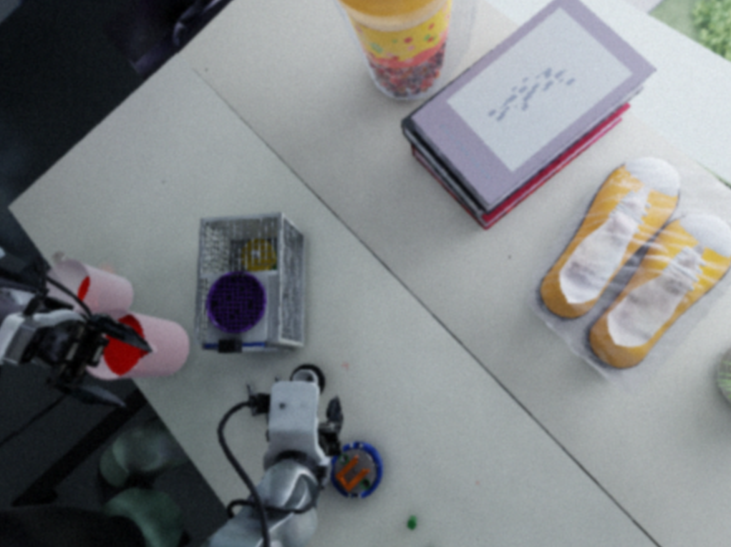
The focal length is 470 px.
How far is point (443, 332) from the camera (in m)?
0.651
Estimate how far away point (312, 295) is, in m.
0.691
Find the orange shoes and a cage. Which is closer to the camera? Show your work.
Orange shoes: pixel (610, 292), depth ≈ 53.9 cm
Cage: pixel (262, 295), depth ≈ 59.5 cm
Compare the depths: 53.9 < 59.5
Closer to the camera: orange shoes
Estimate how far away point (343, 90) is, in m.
0.747
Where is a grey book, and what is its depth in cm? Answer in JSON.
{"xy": [415, 138], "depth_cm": 63.7}
